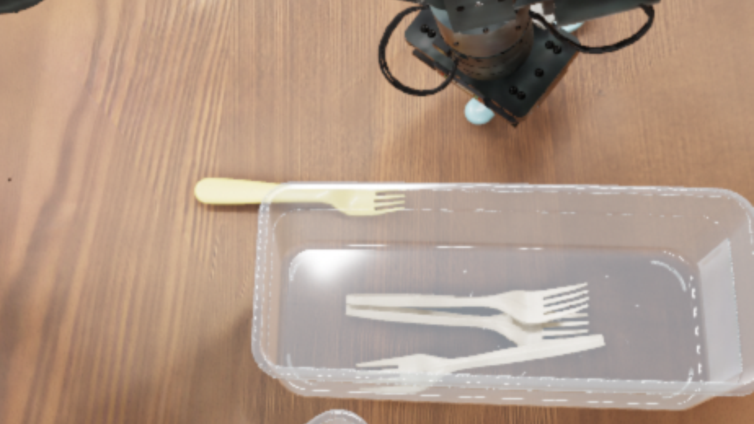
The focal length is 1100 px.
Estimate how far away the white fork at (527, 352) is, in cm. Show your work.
Real span ≈ 14.0 cm
Edge pixels: (398, 367), (605, 344)
Apparent span = sqrt((605 - 398)^2 + (367 - 344)^2) = 208 px
Depth = focal length * real span / apparent span = 1100 * 14.0 / 208 = 74.0 cm
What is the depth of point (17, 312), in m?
0.827
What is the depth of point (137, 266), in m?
0.831
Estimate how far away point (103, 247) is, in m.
0.839
